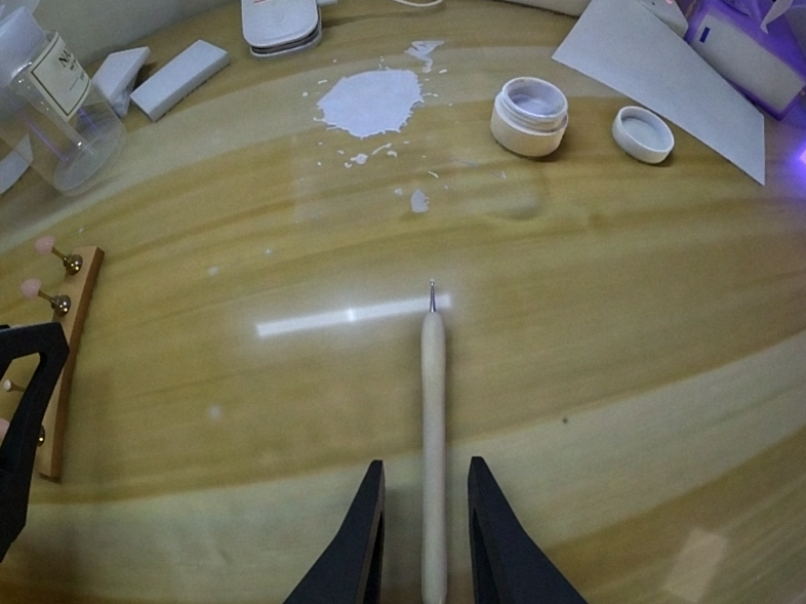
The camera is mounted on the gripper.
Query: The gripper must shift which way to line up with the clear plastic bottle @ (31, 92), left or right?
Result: left
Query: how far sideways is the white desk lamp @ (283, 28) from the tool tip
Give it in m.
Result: left by 0.081 m
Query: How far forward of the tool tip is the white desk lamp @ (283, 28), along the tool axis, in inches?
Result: ~7.4 in
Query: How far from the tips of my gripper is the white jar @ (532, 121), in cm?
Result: ~14.4 cm
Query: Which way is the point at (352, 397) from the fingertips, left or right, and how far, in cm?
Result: left by 2.6 cm
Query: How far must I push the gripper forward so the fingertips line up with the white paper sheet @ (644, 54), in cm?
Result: ~19.8 cm
